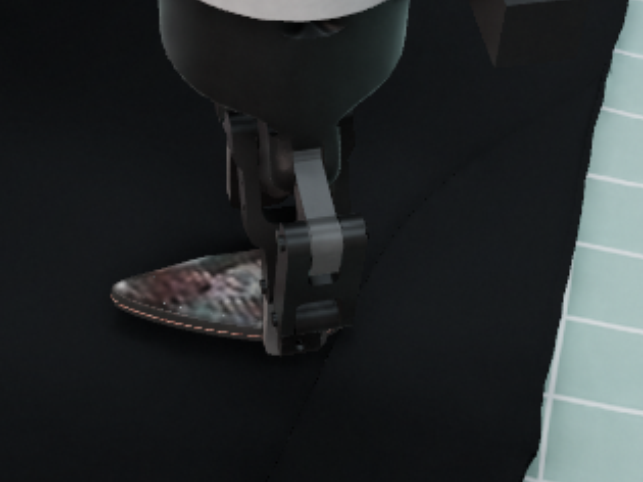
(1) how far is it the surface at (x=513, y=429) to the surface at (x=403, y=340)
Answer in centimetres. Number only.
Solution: 5.8
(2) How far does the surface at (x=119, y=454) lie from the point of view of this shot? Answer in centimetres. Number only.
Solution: 57.0
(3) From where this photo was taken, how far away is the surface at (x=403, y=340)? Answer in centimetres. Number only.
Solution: 60.3
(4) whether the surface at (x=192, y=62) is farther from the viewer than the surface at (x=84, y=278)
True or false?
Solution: false
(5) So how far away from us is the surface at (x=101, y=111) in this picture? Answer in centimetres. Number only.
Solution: 67.0
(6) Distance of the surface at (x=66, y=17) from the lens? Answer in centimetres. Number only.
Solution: 70.2
